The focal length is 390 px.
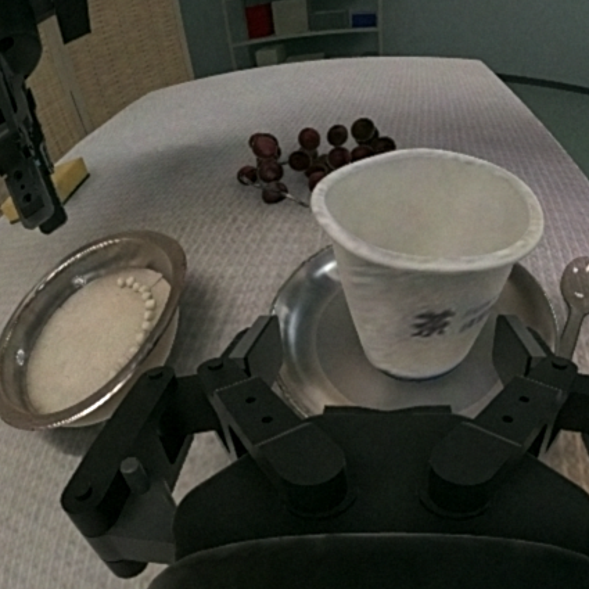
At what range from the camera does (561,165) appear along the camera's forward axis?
27.9 centimetres

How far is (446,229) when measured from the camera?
161 millimetres

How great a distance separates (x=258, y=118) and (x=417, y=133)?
203mm

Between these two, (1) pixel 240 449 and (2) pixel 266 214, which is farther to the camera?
(2) pixel 266 214

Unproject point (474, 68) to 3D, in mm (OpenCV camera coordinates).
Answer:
(287, -407, 547)

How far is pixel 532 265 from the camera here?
0.199 meters

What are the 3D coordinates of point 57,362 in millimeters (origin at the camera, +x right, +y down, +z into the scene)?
(-140, 34, 196)

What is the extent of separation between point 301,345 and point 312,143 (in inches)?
6.73

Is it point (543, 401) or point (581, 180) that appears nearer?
point (543, 401)

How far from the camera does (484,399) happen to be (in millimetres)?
148

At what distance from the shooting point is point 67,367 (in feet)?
0.626

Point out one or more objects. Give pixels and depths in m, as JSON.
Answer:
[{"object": "steel bowl", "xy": [42, 293], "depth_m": 0.222}, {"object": "white paper cup", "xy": [424, 293], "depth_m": 0.112}, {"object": "dark red grapes", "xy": [266, 143], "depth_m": 0.283}]

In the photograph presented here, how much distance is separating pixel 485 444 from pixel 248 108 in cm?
52.4

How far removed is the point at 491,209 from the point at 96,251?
9.10 inches

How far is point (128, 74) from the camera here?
3.087 feet

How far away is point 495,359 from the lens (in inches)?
5.23

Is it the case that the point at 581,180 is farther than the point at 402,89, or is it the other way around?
the point at 402,89

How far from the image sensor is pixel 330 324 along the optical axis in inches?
7.69
